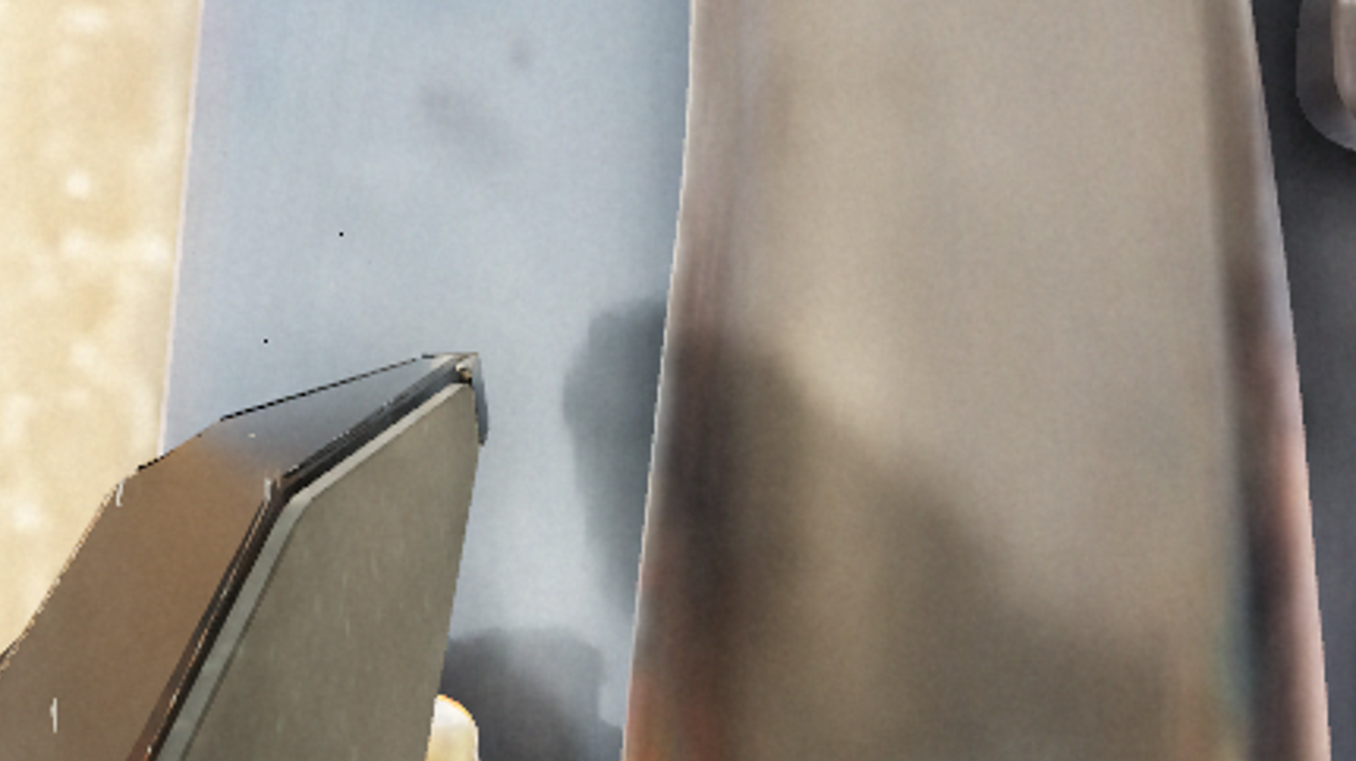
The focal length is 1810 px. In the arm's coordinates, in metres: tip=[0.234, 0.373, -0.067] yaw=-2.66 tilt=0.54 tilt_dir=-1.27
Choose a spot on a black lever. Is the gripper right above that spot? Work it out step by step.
Black lever: pixel (1354, 58)
Spot straight below the gripper: (954, 366)
Error right in the picture ≈ 0.025 m
Error up in the picture ≈ 0.020 m
Picture right, in the arm's axes = (cos(yaw), sin(yaw)) = (cos(-2.66), sin(-2.66)) = (-0.886, -0.463)
Picture up, in the arm's axes = (-sin(yaw), cos(yaw)) = (0.463, -0.886)
Move = error right × picture right + error up × picture up = 0.025 × (-0.886, -0.463) + 0.020 × (0.463, -0.886) = (-0.013, -0.029) m
Goal = tip + move = (0.234, 0.373) + (-0.013, -0.029) = (0.221, 0.344) m
Length of the move = √((-0.013)² + (-0.029)²) = 0.032 m
Lined up (within 0.02 m)? 0.032 ≥ 0.02, so no
